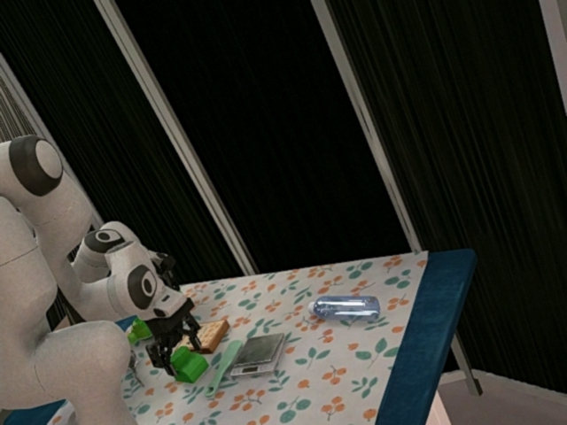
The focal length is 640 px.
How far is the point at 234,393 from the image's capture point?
1389mm

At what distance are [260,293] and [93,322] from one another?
2.529 feet

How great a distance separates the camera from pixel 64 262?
128.1 centimetres

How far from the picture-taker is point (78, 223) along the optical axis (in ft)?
3.90

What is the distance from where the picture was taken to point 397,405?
1.16m

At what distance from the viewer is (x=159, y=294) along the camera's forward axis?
142.6cm

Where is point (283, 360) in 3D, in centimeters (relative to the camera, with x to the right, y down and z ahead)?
(0.1, 33.2, 142.2)

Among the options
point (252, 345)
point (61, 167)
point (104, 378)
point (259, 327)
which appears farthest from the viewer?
point (259, 327)

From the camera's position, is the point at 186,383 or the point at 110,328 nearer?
the point at 110,328

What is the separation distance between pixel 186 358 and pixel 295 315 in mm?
283

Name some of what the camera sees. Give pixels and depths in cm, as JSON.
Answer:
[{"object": "green toy block", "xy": [187, 367], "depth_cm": 149.6}, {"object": "blue plastic water bottle", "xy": [362, 310], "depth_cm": 139.7}, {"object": "light green brush", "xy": [235, 344], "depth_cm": 151.7}, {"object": "digital scale", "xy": [261, 353], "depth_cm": 144.9}]

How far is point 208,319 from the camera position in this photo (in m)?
1.74

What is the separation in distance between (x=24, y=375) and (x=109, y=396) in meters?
0.14

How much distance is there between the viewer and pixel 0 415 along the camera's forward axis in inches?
93.96

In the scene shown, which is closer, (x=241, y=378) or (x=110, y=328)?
(x=110, y=328)

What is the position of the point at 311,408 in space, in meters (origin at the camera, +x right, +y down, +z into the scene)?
(0.054, 0.383, 1.241)

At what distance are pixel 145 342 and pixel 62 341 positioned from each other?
2.581 feet

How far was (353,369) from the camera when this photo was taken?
50.98 inches
